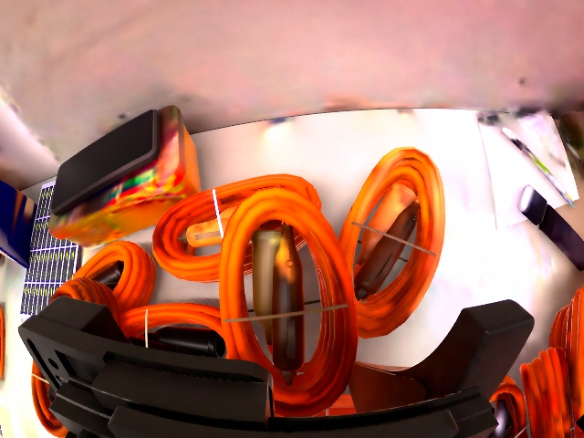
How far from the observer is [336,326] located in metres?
0.141

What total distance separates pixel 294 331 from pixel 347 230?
80 millimetres

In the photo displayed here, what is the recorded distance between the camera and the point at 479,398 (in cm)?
3.1

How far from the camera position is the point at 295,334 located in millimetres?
142

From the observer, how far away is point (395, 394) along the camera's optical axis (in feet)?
0.246

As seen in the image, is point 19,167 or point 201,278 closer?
point 201,278

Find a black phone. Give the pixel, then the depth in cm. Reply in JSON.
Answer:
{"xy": [104, 161], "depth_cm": 20.3}

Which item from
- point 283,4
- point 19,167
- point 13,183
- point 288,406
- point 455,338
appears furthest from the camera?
point 13,183

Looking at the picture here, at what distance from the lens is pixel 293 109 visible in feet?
0.942

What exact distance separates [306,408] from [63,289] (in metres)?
0.190

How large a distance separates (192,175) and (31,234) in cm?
32.5

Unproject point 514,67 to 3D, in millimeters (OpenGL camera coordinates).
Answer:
(275, 187, -203)

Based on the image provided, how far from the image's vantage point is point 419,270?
169mm

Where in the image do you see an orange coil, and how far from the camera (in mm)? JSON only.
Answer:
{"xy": [286, 318], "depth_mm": 143}

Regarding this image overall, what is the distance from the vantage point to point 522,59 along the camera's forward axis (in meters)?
0.189

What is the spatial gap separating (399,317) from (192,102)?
0.289 metres

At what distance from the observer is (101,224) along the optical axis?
21.6 cm

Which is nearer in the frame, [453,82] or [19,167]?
[453,82]

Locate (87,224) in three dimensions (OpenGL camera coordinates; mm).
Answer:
(-199, -6, -201)
